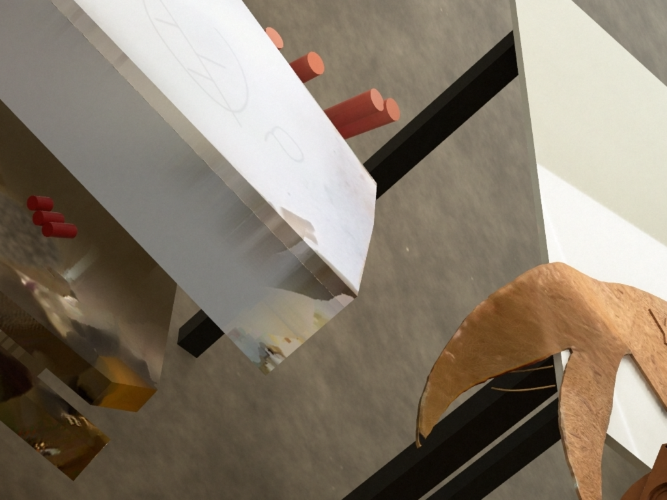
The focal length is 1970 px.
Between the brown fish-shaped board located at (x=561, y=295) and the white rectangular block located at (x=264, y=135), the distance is 0.32 metres.
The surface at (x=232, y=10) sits 1.97 metres from the camera.
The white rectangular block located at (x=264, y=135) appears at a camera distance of 1.84 metres.
